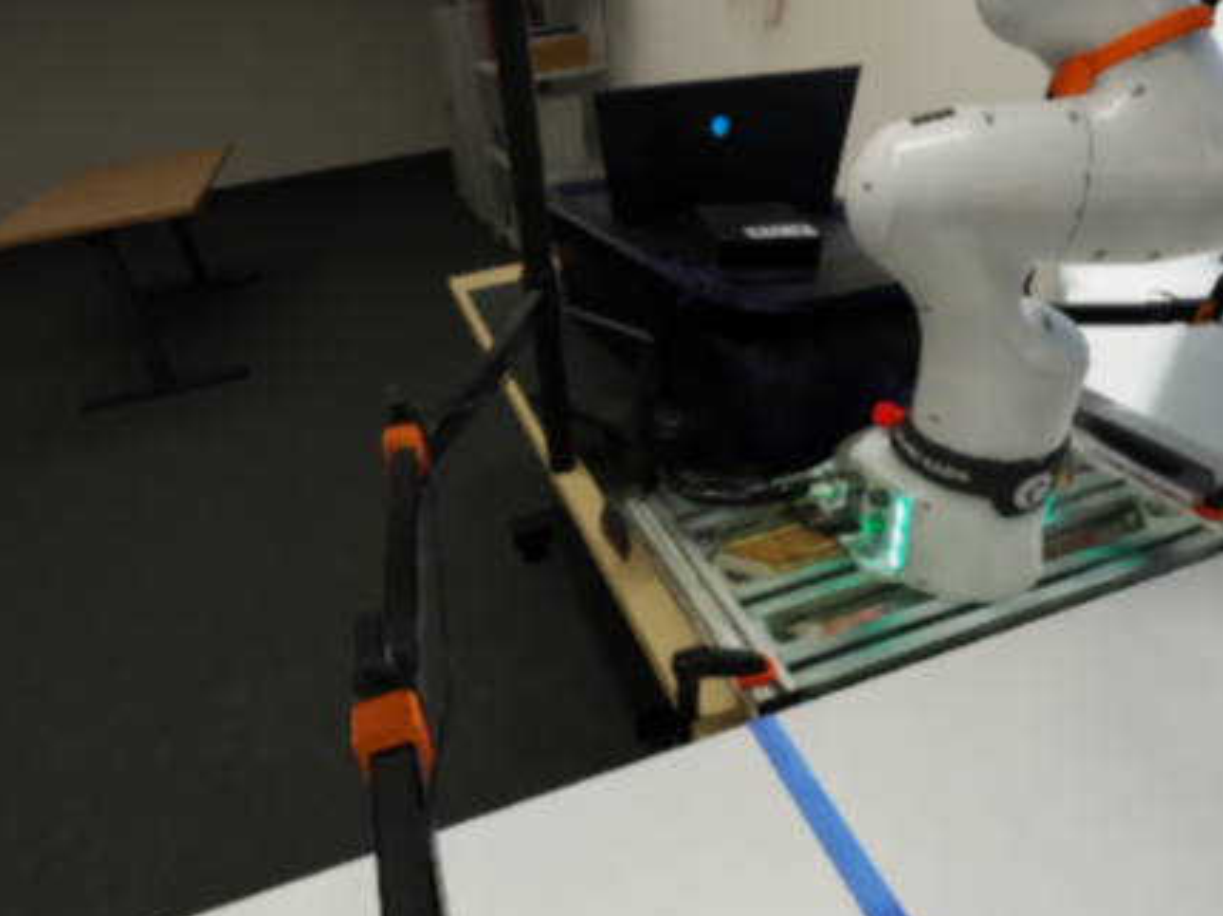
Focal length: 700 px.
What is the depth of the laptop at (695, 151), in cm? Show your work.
Real size ≈ 30.4 cm
Edges: (603, 160), (847, 138)
Size in the image = √((847 − 603)² + (160 − 138)²) = 245 px
Distance = focal length × real size / size in the image = 700 × 30.4 / 245 = 86.9 cm
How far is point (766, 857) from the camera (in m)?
0.458
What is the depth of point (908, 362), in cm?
83.8
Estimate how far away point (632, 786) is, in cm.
50.9
